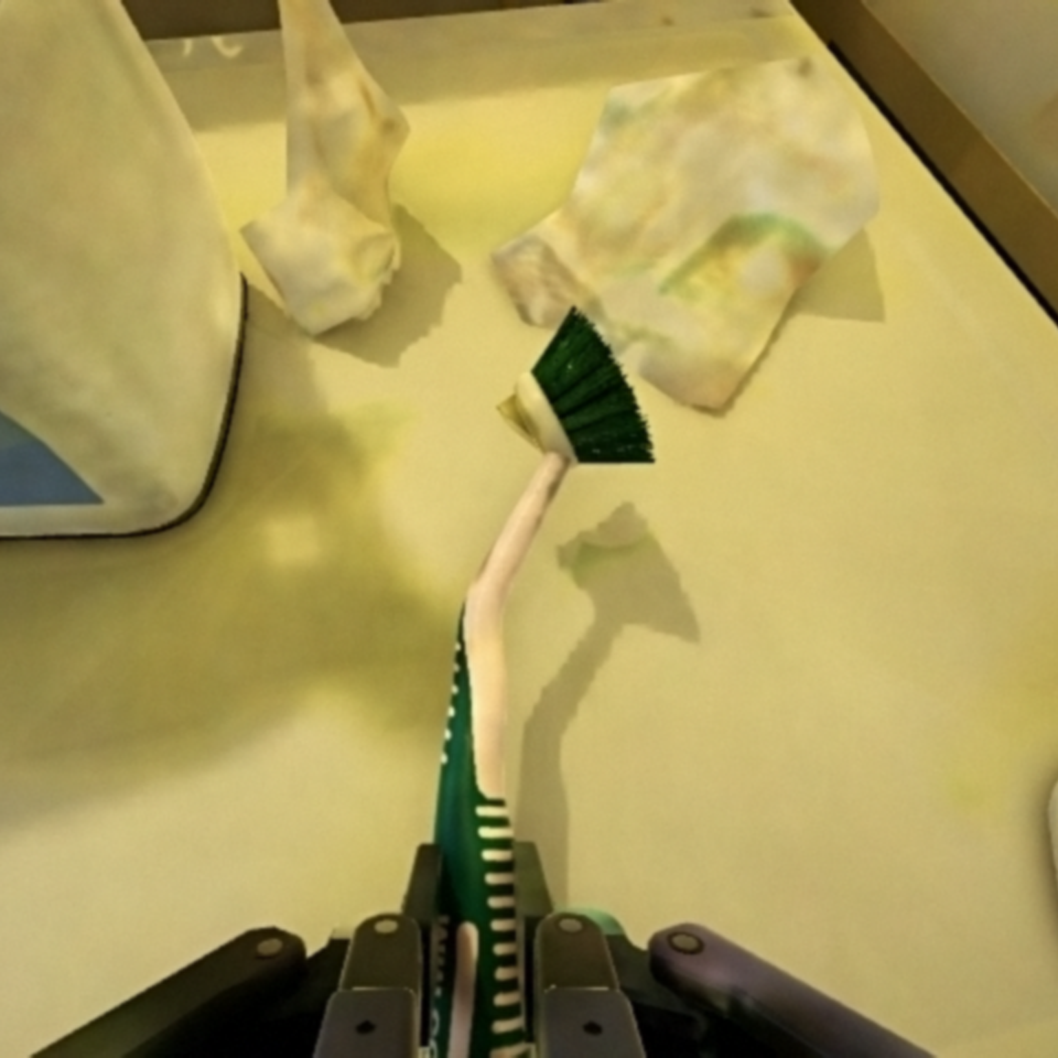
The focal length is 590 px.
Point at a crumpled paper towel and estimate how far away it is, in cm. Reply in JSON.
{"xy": [679, 292], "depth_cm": 29.3}
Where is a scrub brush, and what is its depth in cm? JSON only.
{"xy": [574, 428], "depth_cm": 17.7}
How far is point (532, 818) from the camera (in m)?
0.198
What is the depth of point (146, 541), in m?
0.241
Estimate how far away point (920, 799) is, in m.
0.202
